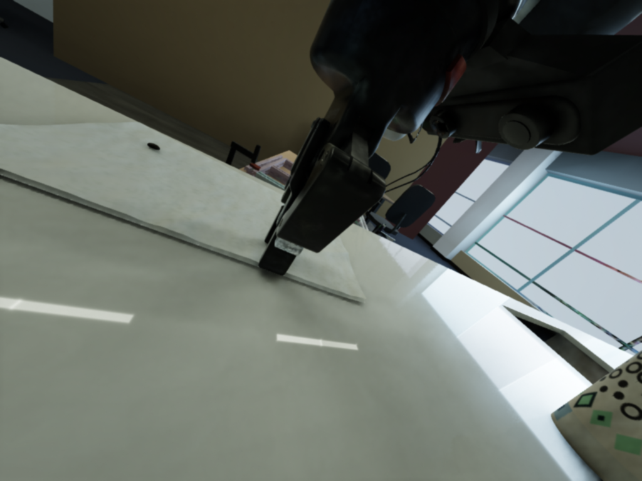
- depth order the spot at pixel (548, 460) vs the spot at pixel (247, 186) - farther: the spot at pixel (247, 186)
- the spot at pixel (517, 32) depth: 9.1 centimeters
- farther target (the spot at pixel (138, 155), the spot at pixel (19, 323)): the spot at pixel (138, 155)
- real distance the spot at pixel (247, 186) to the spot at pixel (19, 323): 22.1 centimeters
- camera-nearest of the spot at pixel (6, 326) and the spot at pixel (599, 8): the spot at pixel (6, 326)
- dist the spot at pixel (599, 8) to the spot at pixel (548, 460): 31.4 centimeters
